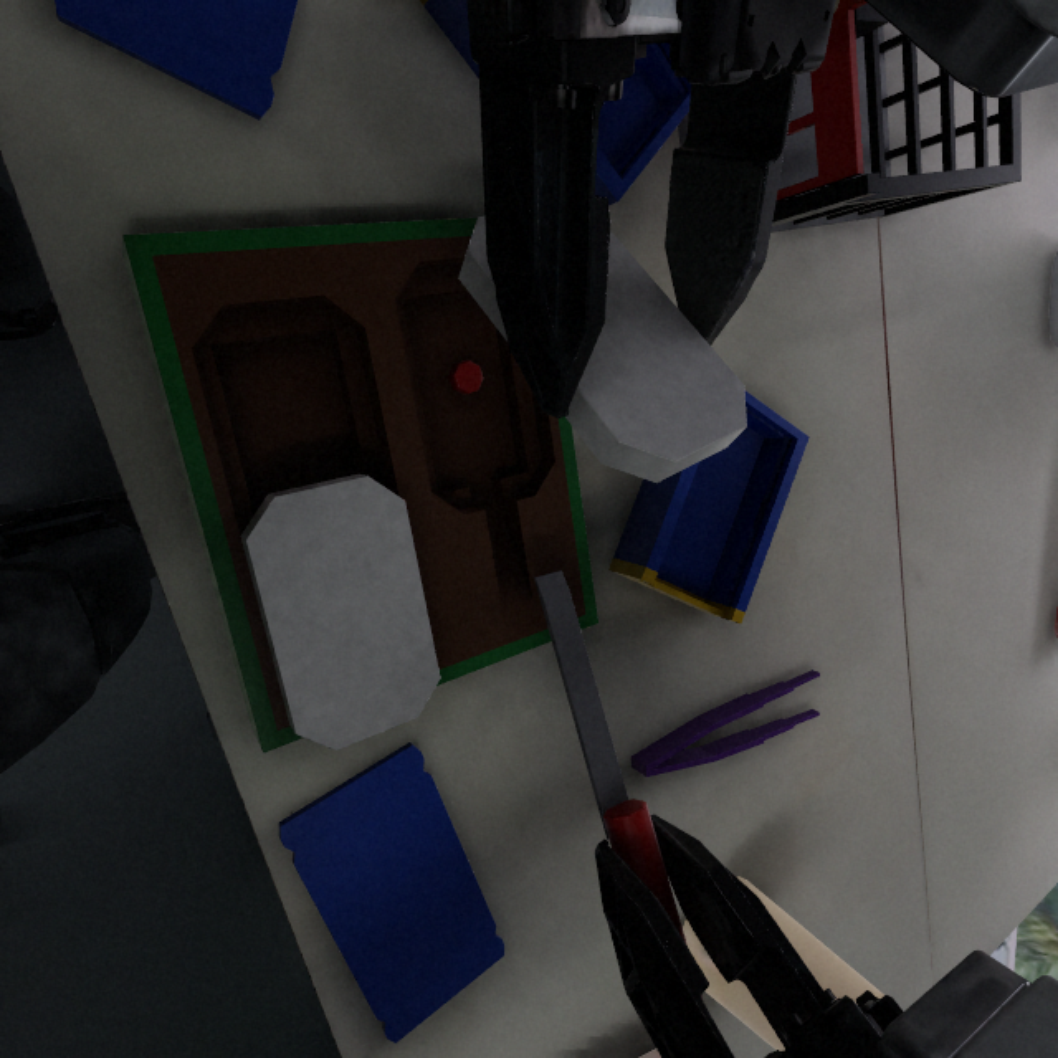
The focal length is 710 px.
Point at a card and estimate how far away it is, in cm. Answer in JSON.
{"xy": [374, 870], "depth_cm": 28.3}
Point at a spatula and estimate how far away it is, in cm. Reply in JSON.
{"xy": [614, 805], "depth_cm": 24.9}
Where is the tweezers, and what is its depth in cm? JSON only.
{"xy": [670, 756], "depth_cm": 34.8}
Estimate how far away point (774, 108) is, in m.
0.17
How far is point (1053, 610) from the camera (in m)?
0.56
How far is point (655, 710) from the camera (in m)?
0.36
